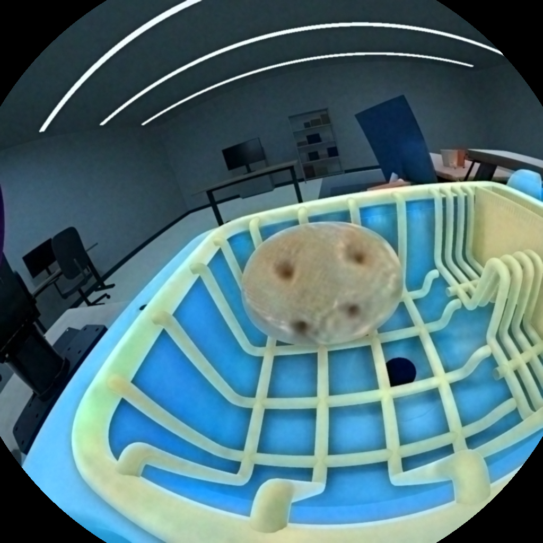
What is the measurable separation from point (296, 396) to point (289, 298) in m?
0.045

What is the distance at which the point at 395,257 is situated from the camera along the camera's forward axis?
0.080 metres

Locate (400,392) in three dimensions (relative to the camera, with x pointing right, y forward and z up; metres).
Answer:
(0.048, 0.062, -0.044)

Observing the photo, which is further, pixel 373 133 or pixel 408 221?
pixel 373 133

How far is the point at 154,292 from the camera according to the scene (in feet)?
0.285

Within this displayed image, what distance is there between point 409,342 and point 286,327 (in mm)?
63

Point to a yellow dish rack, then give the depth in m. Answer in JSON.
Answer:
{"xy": [508, 226], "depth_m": 0.057}

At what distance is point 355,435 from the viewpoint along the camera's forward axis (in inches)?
2.42

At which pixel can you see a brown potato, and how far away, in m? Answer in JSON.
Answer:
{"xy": [318, 276], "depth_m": 0.077}

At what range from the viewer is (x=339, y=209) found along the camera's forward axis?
0.104 m

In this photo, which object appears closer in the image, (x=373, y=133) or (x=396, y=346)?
(x=396, y=346)

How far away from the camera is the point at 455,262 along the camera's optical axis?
0.103 m

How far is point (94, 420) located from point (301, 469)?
68 mm

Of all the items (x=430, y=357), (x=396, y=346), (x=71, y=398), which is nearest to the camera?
(x=71, y=398)

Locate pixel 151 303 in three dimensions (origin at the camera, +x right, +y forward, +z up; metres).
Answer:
(-0.039, 0.063, -0.010)

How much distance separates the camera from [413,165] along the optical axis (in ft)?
1.776

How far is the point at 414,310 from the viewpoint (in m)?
0.092

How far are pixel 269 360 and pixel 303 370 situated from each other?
1.7cm

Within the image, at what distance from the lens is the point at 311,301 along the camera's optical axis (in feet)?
0.254
